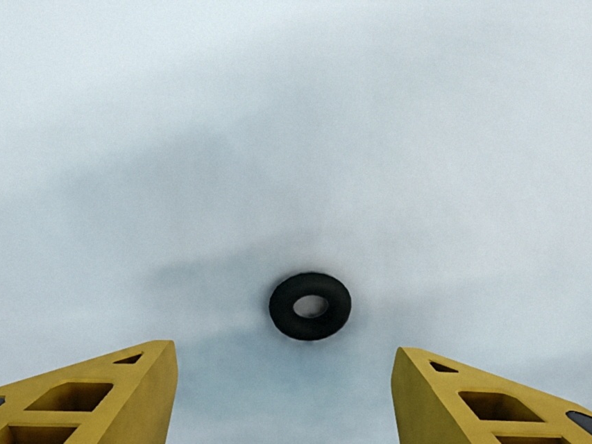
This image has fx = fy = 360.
What's the distance to the black ring seen at (x=341, y=306) from the camera position?
Options: 26 cm | 11 cm | 17 cm
11 cm
In the actual world, the black ring seen at (x=341, y=306) is how far from the spot at (x=461, y=47)?
Options: 7 cm | 49 cm | 26 cm | 14 cm
7 cm
The spot at (x=148, y=125) or the spot at (x=266, y=331): which one is farther away from the camera?
Options: the spot at (x=148, y=125) | the spot at (x=266, y=331)
the spot at (x=266, y=331)
From where this photo was taken, how far away is the spot at (x=580, y=141)?
Options: 9 cm | 19 cm
9 cm
What's the depth of the spot at (x=461, y=47) in this frame?
Options: 8 cm | 4 cm
8 cm
